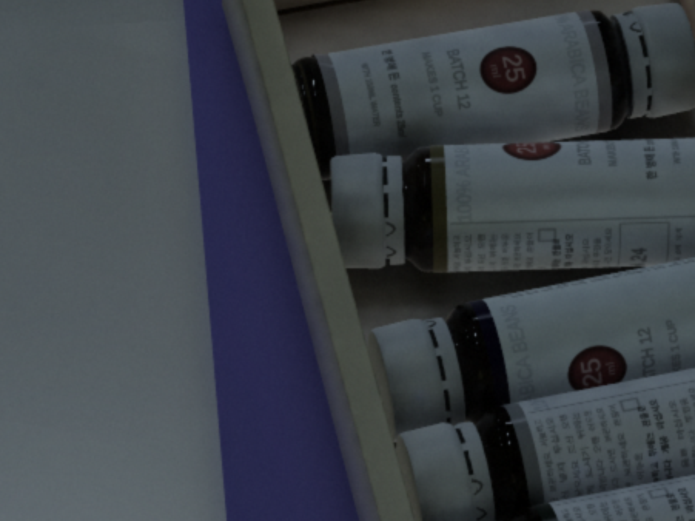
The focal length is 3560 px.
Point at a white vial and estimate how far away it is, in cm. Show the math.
Position in the image: (470, 210)
Edge pixels: (571, 141), (576, 268)
Size in the image = sqrt((576 - 571)**2 + (268 - 141)**2) = 127 px
True size ~ 2.4 cm
Distance from the camera = focal length * true size / size in the image = 3560 * 2.4 / 127 = 67.3 cm
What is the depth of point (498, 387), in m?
0.647
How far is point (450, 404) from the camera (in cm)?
64.8
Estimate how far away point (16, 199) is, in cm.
70.3
